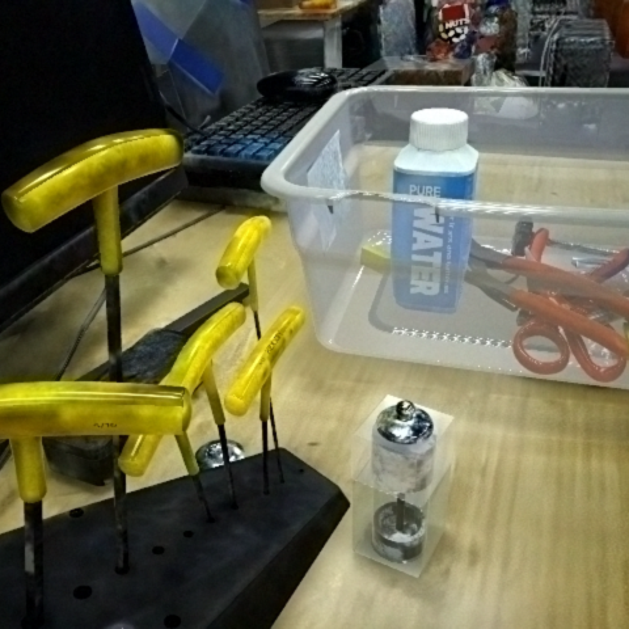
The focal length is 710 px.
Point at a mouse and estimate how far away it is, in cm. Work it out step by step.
Pixel: (311, 88)
Edges: (257, 86), (338, 86)
Size in the image = 338 - 257 = 81 px
Actual size ≈ 10.3 cm
Depth = focal length · actual size / size in the image = 710 · 10.3 / 81 = 90.3 cm
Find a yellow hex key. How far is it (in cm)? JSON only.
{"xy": [199, 353], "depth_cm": 30.4}
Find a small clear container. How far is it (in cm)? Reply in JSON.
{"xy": [417, 459], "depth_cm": 31.0}
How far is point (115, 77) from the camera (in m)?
0.548
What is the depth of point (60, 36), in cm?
49.5
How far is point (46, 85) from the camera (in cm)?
48.1
